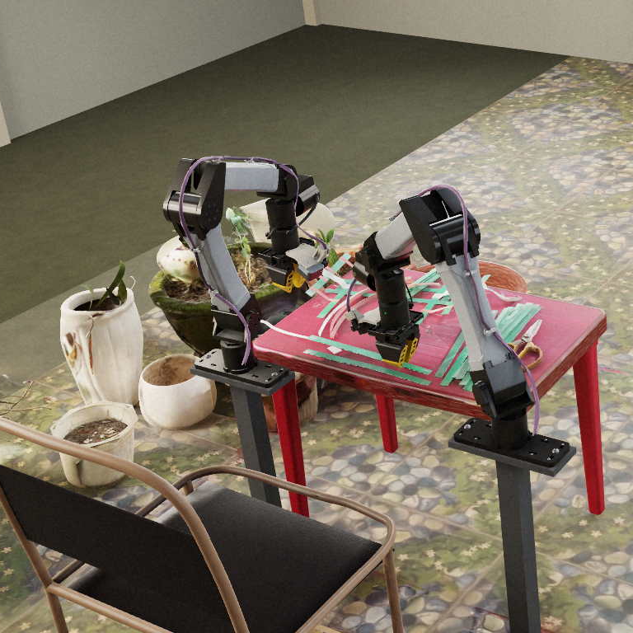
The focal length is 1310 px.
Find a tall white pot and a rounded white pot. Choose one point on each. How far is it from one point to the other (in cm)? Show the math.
Tall white pot: at (113, 344), depth ≈ 340.8 cm
Rounded white pot: at (175, 399), depth ≈ 335.9 cm
Difference in the image plane ≈ 22.0 cm
Depth difference = 340.8 − 335.9 = 4.9 cm
Distance = √(difference in the image plane² + depth difference²) = √(22.0² + 4.9²) = 22.5 cm
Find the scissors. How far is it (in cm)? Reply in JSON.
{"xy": [530, 346], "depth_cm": 256.0}
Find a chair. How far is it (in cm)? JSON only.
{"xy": [276, 574], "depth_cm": 234.1}
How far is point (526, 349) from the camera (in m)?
2.556
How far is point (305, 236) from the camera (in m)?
3.789
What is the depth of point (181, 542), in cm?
194.1
